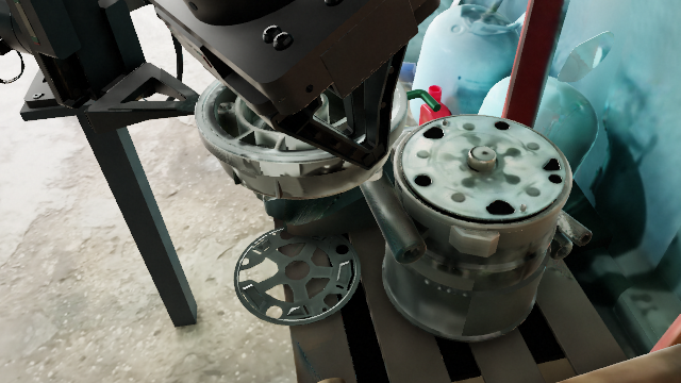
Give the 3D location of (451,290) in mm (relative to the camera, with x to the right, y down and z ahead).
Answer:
(70, 62, 332)

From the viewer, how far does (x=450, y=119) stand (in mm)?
361

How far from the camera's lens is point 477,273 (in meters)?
0.32

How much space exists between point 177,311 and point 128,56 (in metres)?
0.71

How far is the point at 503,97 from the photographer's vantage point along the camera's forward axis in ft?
3.36

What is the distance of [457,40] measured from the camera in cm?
118.4

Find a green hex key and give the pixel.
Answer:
(436, 107)

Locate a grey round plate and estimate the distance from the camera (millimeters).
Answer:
[339,272], 409 millimeters

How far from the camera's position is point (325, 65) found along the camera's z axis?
0.14 meters

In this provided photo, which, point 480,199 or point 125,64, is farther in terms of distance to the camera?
point 125,64

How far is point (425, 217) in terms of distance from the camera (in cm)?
30.9

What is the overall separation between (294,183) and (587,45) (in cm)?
87.6

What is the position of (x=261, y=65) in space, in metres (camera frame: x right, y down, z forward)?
(-0.021, -0.034, 0.142)

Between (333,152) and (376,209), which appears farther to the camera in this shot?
(376,209)

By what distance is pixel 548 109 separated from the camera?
38.59 inches

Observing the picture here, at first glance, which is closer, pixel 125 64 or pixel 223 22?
pixel 223 22

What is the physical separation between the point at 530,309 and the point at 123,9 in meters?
0.36

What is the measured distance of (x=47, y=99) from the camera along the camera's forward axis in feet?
1.92

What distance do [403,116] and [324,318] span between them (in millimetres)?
183
